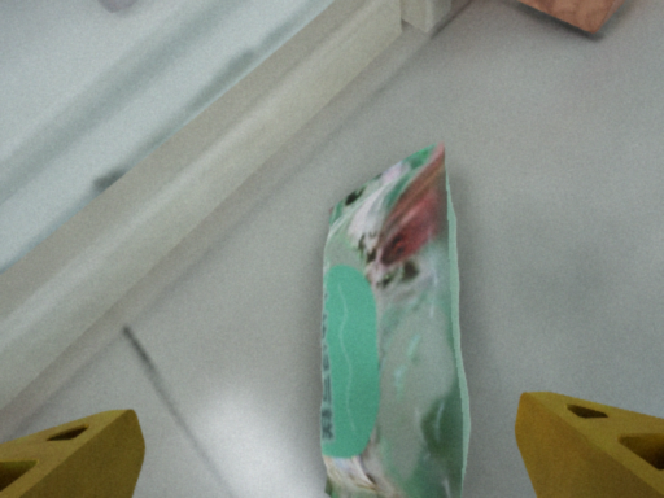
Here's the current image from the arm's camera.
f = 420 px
Find the distance between the spot at pixel (46, 475) and the camera. I need it in metres. Number only. Answer: 0.065
Which of the two, the green snack bag located at (402, 429) or the spot at pixel (380, 265), is further from the camera? Answer: spot at pixel (380, 265)
distance from camera to the spot at pixel (632, 427)? I need it in metres. Number only. Answer: 0.071
Please determine how far apart the green snack bag located at (402, 429) and the spot at pixel (365, 253) are. I need it in metres. Number only. Answer: 0.072
Estimate depth: the spot at pixel (419, 193). I need it in metres. Number only. Answer: 0.176
Estimate how far from the lens the spot at pixel (380, 323) is. I need it in metres. Number only. Answer: 0.165
